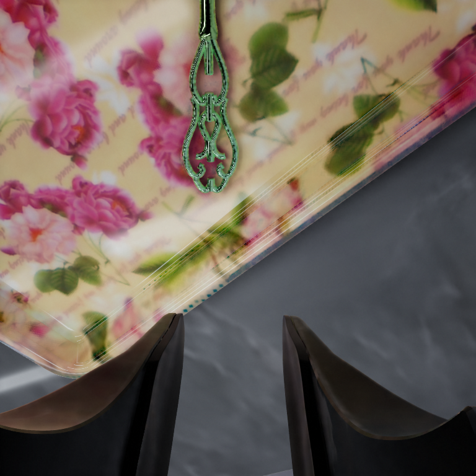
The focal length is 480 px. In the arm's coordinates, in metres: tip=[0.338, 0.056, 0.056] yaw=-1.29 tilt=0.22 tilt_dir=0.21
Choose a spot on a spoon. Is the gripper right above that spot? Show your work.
Spoon: at (210, 148)
Going straight down, the gripper lands at: (237, 189)
Offset right in the image ≈ -0.012 m
Offset up in the image ≈ 0.020 m
Image right, in the arm's axes = (cos(yaw), sin(yaw)) = (cos(-1.29), sin(-1.29)) = (0.277, -0.961)
Image up, in the arm's axes = (-sin(yaw), cos(yaw)) = (0.961, 0.277)
Move = offset right × image right + offset up × image up = -0.012 × (0.277, -0.961) + 0.020 × (0.961, 0.277) = (0.016, 0.017) m
Goal = tip + move = (0.338, 0.056) + (0.016, 0.017) = (0.354, 0.073) m
Length of the move = √(0.016² + 0.017²) = 0.023 m
Lined up (within 0.02 m)? 0.023 ≥ 0.02, so no
